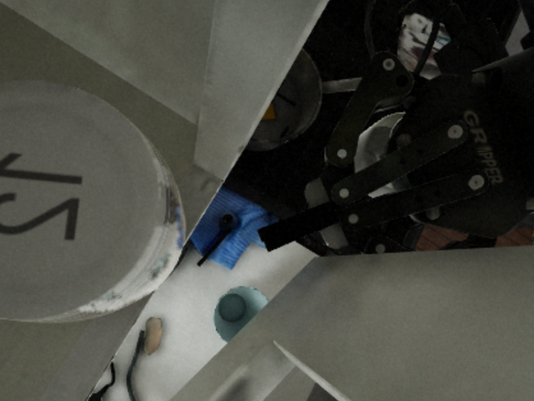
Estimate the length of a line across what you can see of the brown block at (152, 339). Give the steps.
Physical size ~ 5.8 cm
Opposite edges: (151, 353), (154, 318)
Size in the image = sqrt((154 - 151)**2 + (353 - 318)**2) = 35 px
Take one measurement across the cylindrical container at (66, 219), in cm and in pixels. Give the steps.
Physical size ~ 6.7 cm
Opposite edges: (66, 84), (66, 321)
Size in the image = 321 - 84 = 237 px
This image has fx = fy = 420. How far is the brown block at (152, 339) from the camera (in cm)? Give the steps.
Distance = focal length * physical size / size in the image = 420 * 5.8 / 35 = 69.6 cm
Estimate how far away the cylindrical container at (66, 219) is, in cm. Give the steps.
Distance = focal length * physical size / size in the image = 420 * 6.7 / 237 = 11.9 cm
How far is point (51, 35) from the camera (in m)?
0.231
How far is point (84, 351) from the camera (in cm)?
21.6
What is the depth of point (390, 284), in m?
0.137
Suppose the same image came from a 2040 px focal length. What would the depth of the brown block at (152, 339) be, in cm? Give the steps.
Distance = focal length * physical size / size in the image = 2040 * 5.8 / 35 = 338.1 cm
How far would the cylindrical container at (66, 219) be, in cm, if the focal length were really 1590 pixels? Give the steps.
Distance = focal length * physical size / size in the image = 1590 * 6.7 / 237 = 44.9 cm
